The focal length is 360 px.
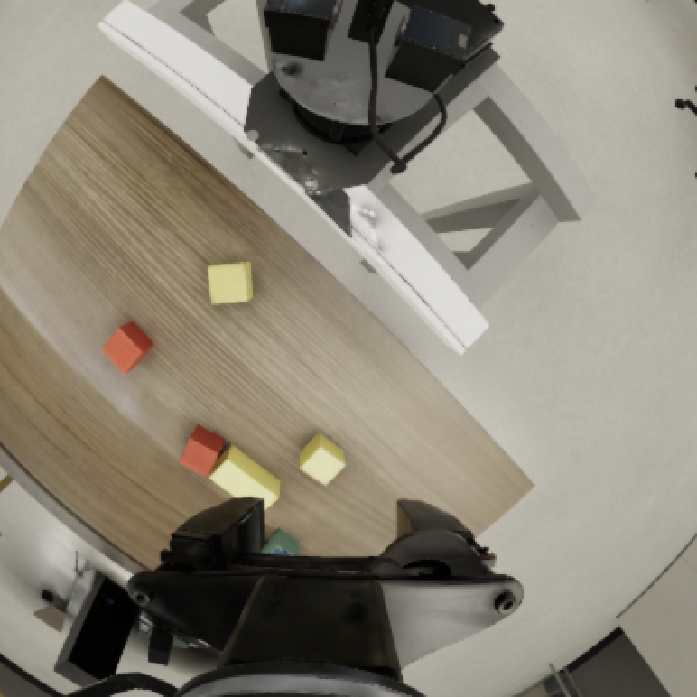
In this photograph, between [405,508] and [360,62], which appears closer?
[405,508]

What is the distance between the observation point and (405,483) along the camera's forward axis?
0.343 metres

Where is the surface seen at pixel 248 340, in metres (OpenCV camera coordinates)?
(-0.083, -0.007, 0.290)

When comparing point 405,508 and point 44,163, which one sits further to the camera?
point 44,163

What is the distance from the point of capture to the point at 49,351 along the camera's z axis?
0.268 meters

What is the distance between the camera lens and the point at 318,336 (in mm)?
297

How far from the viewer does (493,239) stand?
0.354m

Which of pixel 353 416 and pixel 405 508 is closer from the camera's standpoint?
pixel 405 508

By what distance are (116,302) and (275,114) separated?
0.209 metres

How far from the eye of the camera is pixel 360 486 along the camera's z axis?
0.338m

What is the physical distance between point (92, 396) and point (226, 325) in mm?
159

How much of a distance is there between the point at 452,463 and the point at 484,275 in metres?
0.196

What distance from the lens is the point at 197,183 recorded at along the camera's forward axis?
0.254 m

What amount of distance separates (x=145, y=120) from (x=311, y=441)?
12.79 inches

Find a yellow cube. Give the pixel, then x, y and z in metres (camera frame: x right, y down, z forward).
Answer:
(325,459), at (-0.019, 0.094, 0.294)

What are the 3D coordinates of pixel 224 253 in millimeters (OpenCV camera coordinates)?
(-99, -76, 271)

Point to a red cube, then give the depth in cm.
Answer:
(195, 448), 27.9 cm

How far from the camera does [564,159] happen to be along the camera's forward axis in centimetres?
29.0

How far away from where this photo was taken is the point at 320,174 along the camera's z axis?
0.876 feet
